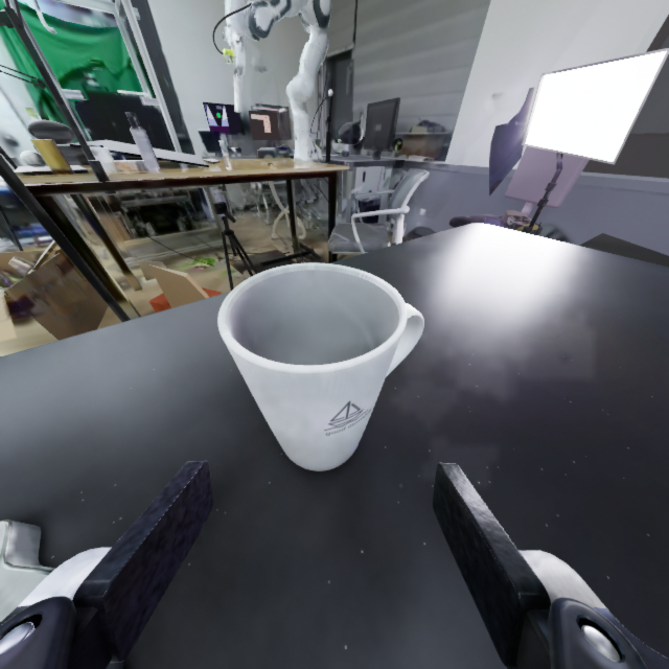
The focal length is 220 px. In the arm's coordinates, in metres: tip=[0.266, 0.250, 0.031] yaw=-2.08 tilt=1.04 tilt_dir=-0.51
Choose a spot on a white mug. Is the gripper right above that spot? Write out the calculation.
White mug: at (301, 361)
Going straight down, the gripper lands at: (326, 499)
Error right in the image ≈ -0.022 m
Error up in the image ≈ 0.083 m
Image right, in the arm's axes = (cos(yaw), sin(yaw)) = (cos(-2.08), sin(-2.08)) = (-0.487, -0.873)
Image up, in the arm's axes = (-sin(yaw), cos(yaw)) = (0.873, -0.487)
Move = error right * image right + error up * image up = -0.022 * (-0.487, -0.873) + 0.083 * (0.873, -0.487) = (0.083, -0.021) m
Target = tip + move = (0.266, 0.250) + (0.083, -0.021) = (0.349, 0.229) m
Distance to move = sqrt(0.083^2 + (-0.021)^2) = 0.086 m
Lined up (within 0.02 m)? 0.086 >= 0.02, so no
